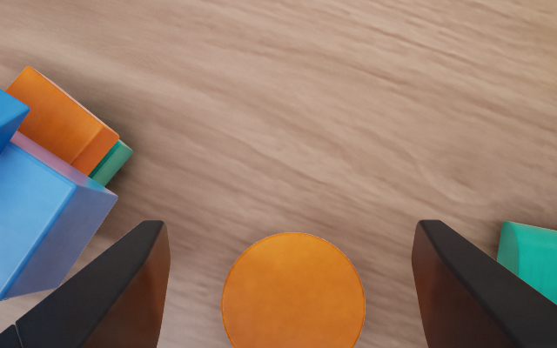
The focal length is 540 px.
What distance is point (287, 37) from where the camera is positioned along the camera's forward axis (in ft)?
0.58

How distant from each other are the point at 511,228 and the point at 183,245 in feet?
0.33

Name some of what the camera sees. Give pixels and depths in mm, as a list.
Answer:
- green rectangular block [119, 153]: 162 mm

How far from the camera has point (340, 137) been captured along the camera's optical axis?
6.80 inches

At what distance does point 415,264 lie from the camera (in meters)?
0.10

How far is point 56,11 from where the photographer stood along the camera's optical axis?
0.18 metres

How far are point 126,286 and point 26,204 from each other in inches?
1.76

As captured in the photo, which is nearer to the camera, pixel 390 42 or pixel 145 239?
pixel 145 239

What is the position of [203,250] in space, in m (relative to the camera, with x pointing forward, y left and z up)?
(0.169, 0.024, -0.024)

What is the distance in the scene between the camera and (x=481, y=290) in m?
0.08

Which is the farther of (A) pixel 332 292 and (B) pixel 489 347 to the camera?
(A) pixel 332 292

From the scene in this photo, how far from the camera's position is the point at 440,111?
0.570 ft

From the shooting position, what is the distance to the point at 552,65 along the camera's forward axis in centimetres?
17.5

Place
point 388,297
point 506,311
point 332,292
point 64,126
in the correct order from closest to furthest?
1. point 506,311
2. point 332,292
3. point 64,126
4. point 388,297

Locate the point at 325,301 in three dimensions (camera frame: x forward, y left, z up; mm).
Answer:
(107, -9, -25)

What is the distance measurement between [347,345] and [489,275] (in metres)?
0.04

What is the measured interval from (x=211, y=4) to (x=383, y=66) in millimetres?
61

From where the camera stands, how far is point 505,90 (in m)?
0.17
